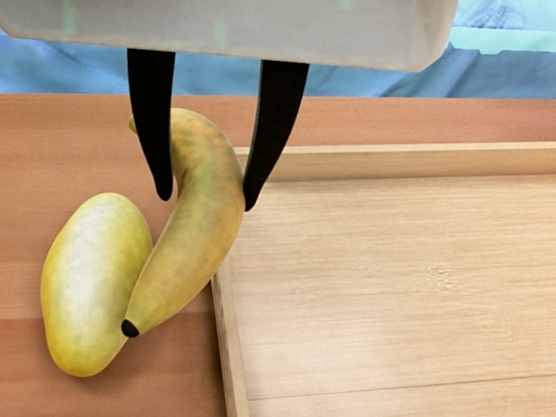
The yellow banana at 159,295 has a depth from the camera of 335mm.
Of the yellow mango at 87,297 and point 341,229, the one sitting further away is point 341,229.
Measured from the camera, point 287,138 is 357mm away.
